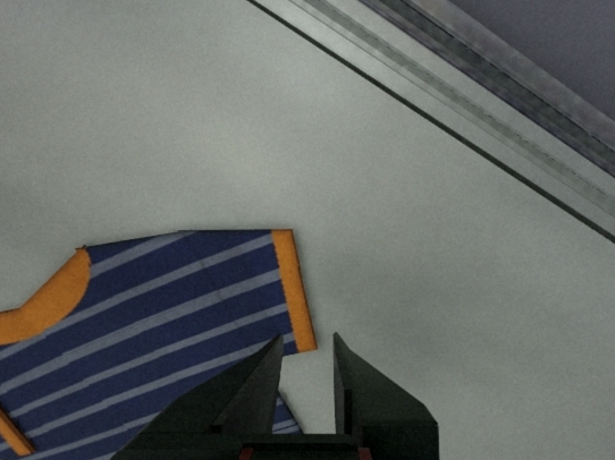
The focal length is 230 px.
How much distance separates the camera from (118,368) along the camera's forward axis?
0.20m

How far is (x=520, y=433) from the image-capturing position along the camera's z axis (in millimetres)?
179

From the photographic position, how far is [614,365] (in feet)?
0.51

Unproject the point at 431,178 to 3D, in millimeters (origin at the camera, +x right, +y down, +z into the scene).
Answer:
(82, -32, 144)

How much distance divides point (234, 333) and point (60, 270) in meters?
0.14

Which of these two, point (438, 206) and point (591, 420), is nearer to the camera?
point (438, 206)

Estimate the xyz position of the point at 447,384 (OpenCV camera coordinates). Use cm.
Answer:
(12.1, 13.3, 17.6)

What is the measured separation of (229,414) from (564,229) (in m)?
0.22

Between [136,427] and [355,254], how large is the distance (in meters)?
0.26

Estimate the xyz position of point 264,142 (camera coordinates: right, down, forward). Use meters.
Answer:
(-0.026, -0.054, 0.151)

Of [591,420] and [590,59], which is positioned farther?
[591,420]

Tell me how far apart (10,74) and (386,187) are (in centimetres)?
24.1

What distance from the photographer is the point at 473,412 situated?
7.07 inches

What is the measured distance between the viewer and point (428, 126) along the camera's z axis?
13.8cm

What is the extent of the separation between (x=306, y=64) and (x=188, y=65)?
70 millimetres

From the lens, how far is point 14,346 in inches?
8.01

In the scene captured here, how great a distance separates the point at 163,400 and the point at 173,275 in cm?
12.4

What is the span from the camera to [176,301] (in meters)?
0.18

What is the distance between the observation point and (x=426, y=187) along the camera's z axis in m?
0.14

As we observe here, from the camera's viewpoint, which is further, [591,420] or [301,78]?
[591,420]

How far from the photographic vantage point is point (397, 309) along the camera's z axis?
0.17 m
